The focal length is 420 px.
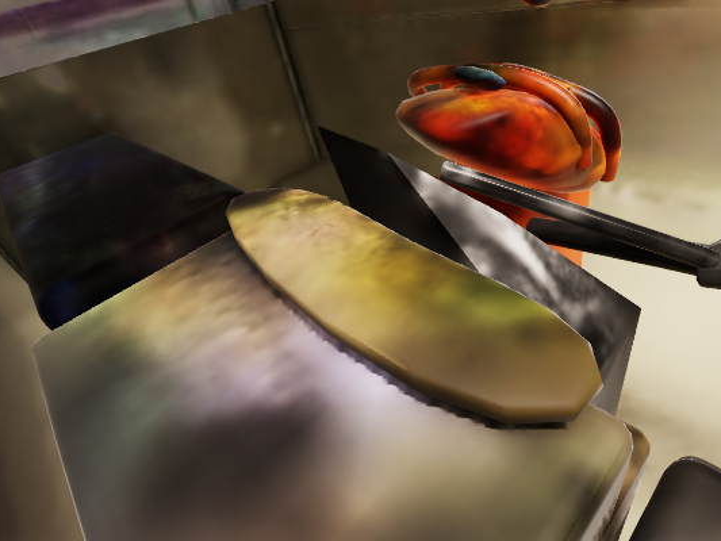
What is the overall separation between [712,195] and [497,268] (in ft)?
0.636

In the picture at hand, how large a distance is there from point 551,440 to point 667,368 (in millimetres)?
185

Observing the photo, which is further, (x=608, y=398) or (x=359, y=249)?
(x=608, y=398)

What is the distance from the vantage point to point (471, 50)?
28.8 centimetres

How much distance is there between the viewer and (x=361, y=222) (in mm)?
103

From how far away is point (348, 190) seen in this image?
149 millimetres

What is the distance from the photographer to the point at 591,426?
2.39 inches

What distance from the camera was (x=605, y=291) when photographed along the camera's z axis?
129mm

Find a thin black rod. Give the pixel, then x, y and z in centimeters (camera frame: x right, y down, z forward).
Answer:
(666,248), at (8.2, -0.6, 10.7)

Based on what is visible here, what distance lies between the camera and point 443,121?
0.132 m

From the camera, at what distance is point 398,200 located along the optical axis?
0.130 meters

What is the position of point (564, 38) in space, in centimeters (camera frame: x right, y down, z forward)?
(12.0, -13.6, 23.8)

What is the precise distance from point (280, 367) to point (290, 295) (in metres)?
0.015

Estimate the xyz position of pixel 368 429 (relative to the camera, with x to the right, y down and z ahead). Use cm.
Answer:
(0.1, 2.6, 6.9)

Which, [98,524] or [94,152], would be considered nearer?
[98,524]

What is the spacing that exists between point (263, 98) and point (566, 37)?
0.311m

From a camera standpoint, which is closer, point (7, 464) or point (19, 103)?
point (7, 464)

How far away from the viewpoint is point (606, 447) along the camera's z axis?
58mm
